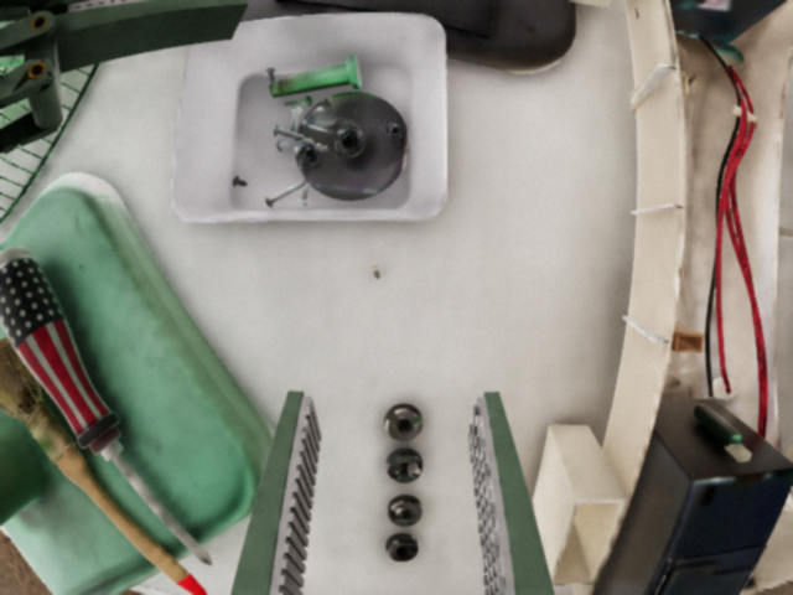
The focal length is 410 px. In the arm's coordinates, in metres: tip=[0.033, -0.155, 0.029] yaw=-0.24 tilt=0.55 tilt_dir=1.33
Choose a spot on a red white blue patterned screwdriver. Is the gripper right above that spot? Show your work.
Red white blue patterned screwdriver: at (41, 339)
Going straight down, the gripper lands at: (394, 363)
Gap right in the picture ≈ -0.156 m
Gap up in the picture ≈ 0.018 m
Picture right, in the arm's axes = (cos(yaw), sin(yaw)) = (cos(-0.24), sin(-0.24)) = (0.971, -0.238)
Picture up, in the arm's axes = (-sin(yaw), cos(yaw)) = (0.238, 0.971)
Move = gap right · picture right + gap up · picture up = -0.156 · (0.971, -0.238) + 0.018 · (0.238, 0.971) = (-0.147, 0.055) m
Goal = tip + move = (0.033, -0.155) + (-0.147, 0.055) = (-0.114, -0.100) m
Length of the move = √((-0.147)² + 0.055²) = 0.157 m
Lined up (within 0.02 m)? 0.157 ≥ 0.02, so no
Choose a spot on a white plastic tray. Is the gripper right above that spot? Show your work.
White plastic tray: at (388, 53)
Going straight down, the gripper lands at: (394, 363)
Gap right in the picture ≈ -0.003 m
Gap up in the picture ≈ 0.143 m
Picture right, in the arm's axes = (cos(yaw), sin(yaw)) = (cos(-0.24), sin(-0.24)) = (0.971, -0.238)
Picture up, in the arm's axes = (-sin(yaw), cos(yaw)) = (0.238, 0.971)
Move = gap right · picture right + gap up · picture up = -0.003 · (0.971, -0.238) + 0.143 · (0.238, 0.971) = (0.031, 0.140) m
Goal = tip + move = (0.033, -0.155) + (0.031, 0.140) = (0.064, -0.015) m
Length of the move = √(0.031² + 0.140²) = 0.143 m
Lined up (within 0.02 m)? 0.143 ≥ 0.02, so no
